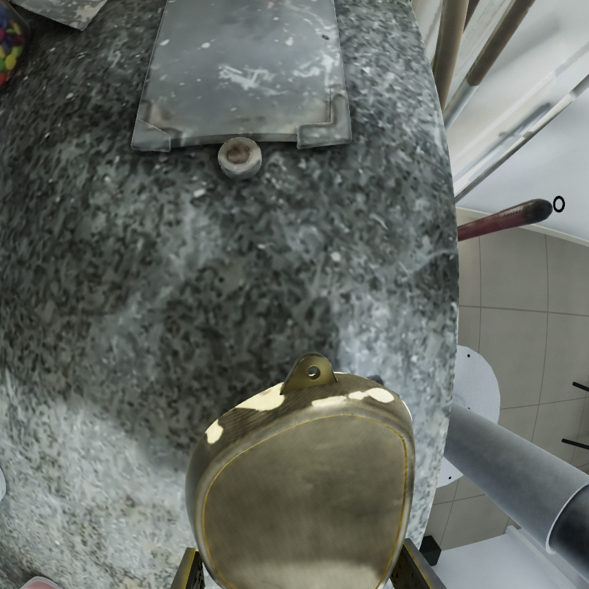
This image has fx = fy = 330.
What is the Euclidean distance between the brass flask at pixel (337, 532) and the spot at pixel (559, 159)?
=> about 100.1 centimetres
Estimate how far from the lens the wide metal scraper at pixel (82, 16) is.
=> about 17.2 centimetres
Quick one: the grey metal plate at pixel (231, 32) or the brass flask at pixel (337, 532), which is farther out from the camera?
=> the grey metal plate
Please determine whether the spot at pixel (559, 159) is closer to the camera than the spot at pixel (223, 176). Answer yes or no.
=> no
